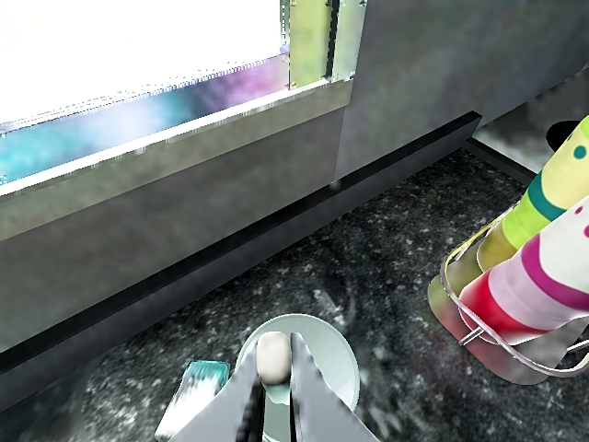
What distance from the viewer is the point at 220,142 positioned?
0.25m

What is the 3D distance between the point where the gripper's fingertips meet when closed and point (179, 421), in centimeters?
21.7

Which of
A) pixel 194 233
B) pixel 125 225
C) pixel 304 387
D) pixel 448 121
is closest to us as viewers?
pixel 304 387

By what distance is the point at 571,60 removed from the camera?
2.106 feet

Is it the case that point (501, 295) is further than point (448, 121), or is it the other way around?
point (448, 121)

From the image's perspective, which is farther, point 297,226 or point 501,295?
point 297,226

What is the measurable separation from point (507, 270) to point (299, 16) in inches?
10.68

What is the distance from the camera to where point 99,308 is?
0.28 meters

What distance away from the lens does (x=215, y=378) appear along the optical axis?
27.4 cm

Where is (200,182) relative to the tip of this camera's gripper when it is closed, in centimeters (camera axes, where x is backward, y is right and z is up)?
(-15.9, -7.8, 7.9)

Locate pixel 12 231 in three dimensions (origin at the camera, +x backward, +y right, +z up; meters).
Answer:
(-0.199, -0.186, -0.007)

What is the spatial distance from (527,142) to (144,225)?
0.59m

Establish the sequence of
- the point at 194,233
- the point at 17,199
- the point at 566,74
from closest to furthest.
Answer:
the point at 17,199 → the point at 194,233 → the point at 566,74

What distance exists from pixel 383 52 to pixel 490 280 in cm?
24.1

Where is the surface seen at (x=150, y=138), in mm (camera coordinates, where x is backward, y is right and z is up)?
(-245, -117, 67)

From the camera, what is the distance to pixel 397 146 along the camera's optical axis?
43.6 centimetres

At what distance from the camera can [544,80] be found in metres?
0.62

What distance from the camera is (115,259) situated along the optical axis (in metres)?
0.27

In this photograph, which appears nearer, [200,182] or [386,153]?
[200,182]

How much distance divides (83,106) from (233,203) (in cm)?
14.9

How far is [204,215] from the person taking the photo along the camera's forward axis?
0.29 metres

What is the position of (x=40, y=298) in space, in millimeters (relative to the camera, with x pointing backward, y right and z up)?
(-247, -208, -64)

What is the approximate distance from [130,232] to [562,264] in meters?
0.33

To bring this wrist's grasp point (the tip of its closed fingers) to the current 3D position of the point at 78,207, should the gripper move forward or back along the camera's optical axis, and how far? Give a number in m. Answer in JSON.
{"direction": "forward", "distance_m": 0.108}

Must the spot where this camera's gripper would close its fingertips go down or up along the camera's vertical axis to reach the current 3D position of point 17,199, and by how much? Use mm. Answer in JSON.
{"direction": "up", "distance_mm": 59}

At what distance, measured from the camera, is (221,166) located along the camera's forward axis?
268 millimetres

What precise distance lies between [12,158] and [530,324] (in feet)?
1.30
